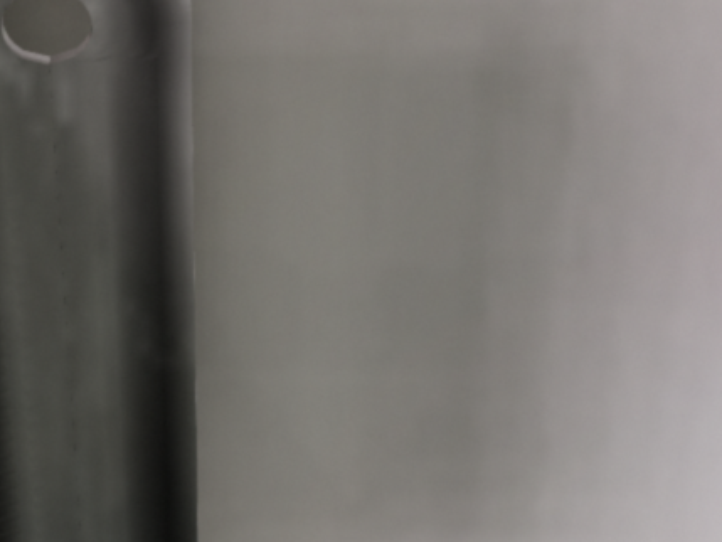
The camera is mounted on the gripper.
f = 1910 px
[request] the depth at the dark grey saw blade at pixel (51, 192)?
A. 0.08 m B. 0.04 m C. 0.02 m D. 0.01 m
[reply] A
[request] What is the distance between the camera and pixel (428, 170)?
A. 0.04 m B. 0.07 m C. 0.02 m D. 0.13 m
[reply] D
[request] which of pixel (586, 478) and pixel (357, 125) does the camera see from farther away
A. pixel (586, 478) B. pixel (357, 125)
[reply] A
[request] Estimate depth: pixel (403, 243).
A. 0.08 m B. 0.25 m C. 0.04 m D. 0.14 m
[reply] D
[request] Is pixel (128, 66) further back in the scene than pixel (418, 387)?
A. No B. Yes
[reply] A
